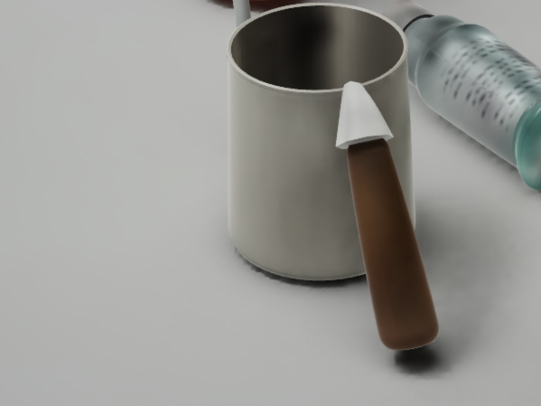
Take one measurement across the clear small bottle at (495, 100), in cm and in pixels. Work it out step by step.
Physical size: about 4.3 cm
Opposite edges: (468, 135), (529, 59)
Size in the image = sqrt((529 - 468)^2 + (135 - 59)^2) = 97 px
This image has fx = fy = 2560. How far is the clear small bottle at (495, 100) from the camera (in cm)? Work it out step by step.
Distance = focal length * physical size / size in the image = 2560 * 4.3 / 97 = 113.5 cm
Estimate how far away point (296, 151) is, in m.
1.009
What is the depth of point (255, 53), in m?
1.055
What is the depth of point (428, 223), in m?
1.079
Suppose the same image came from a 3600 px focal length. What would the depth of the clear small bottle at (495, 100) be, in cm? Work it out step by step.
Distance = focal length * physical size / size in the image = 3600 * 4.3 / 97 = 159.6 cm
